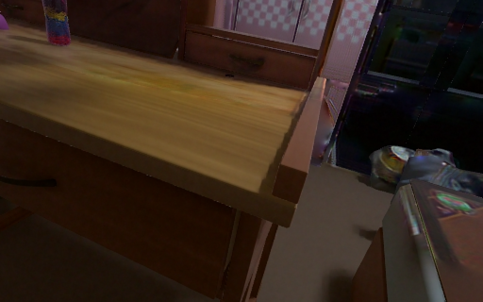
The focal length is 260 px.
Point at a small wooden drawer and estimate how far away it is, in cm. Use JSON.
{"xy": [246, 58], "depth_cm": 51.4}
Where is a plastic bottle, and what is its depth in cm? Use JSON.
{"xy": [56, 6], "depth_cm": 44.1}
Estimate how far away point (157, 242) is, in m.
0.23
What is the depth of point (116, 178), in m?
0.22
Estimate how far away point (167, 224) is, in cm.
21.7
